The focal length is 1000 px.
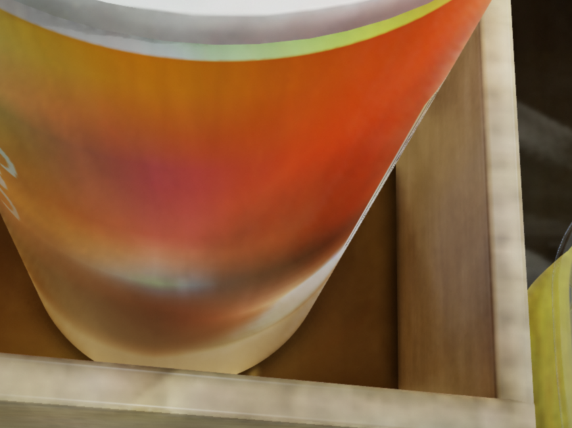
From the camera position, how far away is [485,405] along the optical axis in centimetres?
17.3

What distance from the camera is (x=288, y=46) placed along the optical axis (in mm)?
85

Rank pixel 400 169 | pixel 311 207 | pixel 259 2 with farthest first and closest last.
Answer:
pixel 400 169, pixel 311 207, pixel 259 2

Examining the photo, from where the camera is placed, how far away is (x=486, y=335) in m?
0.183

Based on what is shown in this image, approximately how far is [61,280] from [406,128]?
3.05 inches

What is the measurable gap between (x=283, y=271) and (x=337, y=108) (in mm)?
64

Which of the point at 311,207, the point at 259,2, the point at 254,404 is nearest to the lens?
the point at 259,2

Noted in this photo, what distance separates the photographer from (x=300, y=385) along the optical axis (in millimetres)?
162

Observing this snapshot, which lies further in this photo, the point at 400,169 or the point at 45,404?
the point at 400,169

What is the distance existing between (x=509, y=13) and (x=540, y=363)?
3.17 inches

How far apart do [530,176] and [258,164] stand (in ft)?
0.623

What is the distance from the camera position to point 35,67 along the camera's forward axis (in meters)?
0.094

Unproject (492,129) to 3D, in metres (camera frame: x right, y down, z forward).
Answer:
(0.040, -0.016, 0.192)

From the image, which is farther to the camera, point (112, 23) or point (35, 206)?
point (35, 206)

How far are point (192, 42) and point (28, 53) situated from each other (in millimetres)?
19

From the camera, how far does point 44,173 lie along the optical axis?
0.123 metres

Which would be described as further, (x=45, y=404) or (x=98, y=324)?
(x=98, y=324)

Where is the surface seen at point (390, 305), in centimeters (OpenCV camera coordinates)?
(2.7, 2.4, 26.0)

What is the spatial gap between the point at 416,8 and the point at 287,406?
3.49 inches

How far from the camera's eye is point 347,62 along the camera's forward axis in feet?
0.300

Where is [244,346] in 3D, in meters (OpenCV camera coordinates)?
(-0.009, 0.028, 0.215)

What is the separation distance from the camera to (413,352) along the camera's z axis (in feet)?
0.783

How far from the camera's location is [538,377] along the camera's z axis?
0.229 meters
